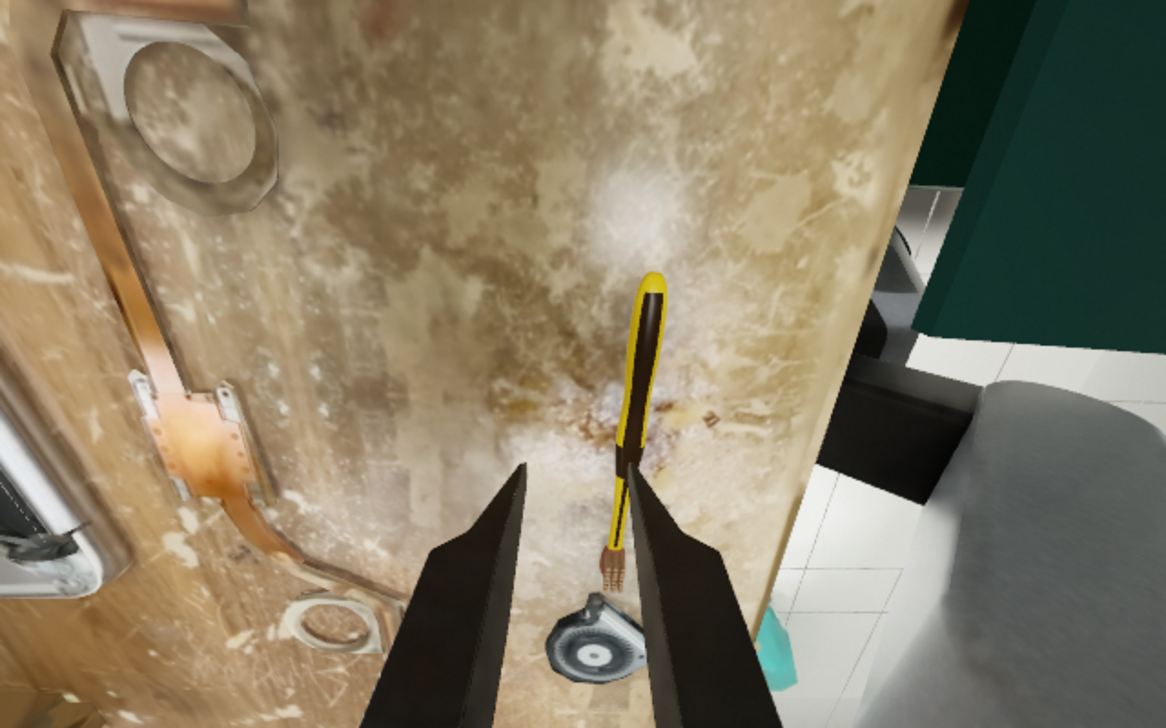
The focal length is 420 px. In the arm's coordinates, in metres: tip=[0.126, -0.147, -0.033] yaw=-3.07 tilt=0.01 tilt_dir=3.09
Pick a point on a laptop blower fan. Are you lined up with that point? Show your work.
Laptop blower fan: at (611, 636)
Where the gripper would land: (577, 379)
Error right in the picture: about 0.016 m
Error up in the picture: about -0.138 m
Picture right, in the arm's axes = (cos(yaw), sin(yaw)) = (cos(-3.07), sin(-3.07)) = (-0.997, -0.072)
Picture up, in the arm's axes = (-sin(yaw), cos(yaw)) = (0.072, -0.997)
Move = error right * picture right + error up * picture up = 0.016 * (-0.997, -0.072) + (-0.138) * (0.072, -0.997) = (-0.026, 0.136) m
Goal = tip + move = (0.126, -0.147) + (-0.026, 0.136) = (0.100, -0.011) m
Distance to move = sqrt((-0.026)^2 + 0.136^2) = 0.138 m
Lined up (within 0.02 m)? 0.138 >= 0.02, so no
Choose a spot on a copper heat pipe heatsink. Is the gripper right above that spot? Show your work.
Copper heat pipe heatsink: at (223, 455)
Where the gripper would land: (577, 379)
Error right in the picture: about -0.135 m
Error up in the picture: about -0.029 m
Picture right, in the arm's axes = (cos(yaw), sin(yaw)) = (cos(-3.07), sin(-3.07)) = (-0.997, -0.072)
Picture up, in the arm's axes = (-sin(yaw), cos(yaw)) = (0.072, -0.997)
Move = error right * picture right + error up * picture up = -0.135 * (-0.997, -0.072) + (-0.029) * (0.072, -0.997) = (0.133, 0.039) m
Goal = tip + move = (0.126, -0.147) + (0.133, 0.039) = (0.259, -0.108) m
Distance to move = sqrt(0.133^2 + 0.039^2) = 0.139 m
Lined up (within 0.02 m)? 0.139 >= 0.02, so no
